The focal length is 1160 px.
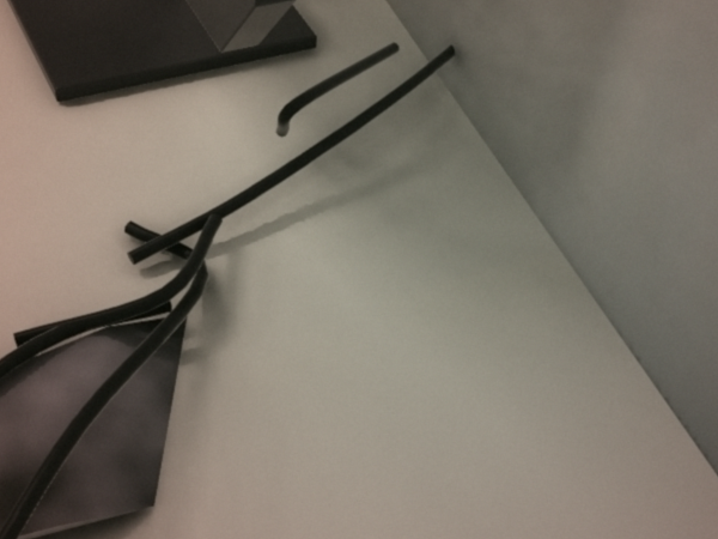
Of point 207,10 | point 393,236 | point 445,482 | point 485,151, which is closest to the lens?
point 445,482

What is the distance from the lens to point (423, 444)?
0.509 m

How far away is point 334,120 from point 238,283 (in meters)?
0.140

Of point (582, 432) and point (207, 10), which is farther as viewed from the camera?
point (207, 10)

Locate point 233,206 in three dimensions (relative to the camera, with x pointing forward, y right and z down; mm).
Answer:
(581, -62, -31)

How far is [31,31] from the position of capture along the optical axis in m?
0.682

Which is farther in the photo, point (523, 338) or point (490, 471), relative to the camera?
point (523, 338)

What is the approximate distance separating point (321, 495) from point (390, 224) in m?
0.171

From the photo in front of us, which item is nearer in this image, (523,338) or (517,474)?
(517,474)

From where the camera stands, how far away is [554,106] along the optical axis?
0.585 metres

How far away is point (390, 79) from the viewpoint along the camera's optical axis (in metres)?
0.696

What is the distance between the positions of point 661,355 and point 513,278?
0.087m

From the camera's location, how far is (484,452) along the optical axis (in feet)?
1.670

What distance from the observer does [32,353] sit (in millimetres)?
499

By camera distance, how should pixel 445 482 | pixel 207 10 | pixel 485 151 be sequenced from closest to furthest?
1. pixel 445 482
2. pixel 207 10
3. pixel 485 151

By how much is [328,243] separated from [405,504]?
0.158m

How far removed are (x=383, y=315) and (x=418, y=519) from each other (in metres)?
0.114

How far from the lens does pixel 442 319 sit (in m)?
0.563

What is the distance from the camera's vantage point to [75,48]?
0.674 meters

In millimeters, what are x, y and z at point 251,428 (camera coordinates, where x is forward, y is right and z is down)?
(509, -47, 69)

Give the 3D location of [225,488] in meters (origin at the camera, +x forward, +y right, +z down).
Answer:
(0.486, -0.056, 0.091)

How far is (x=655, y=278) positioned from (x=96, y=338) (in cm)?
25.4

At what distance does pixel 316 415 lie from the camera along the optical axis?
51.6 cm
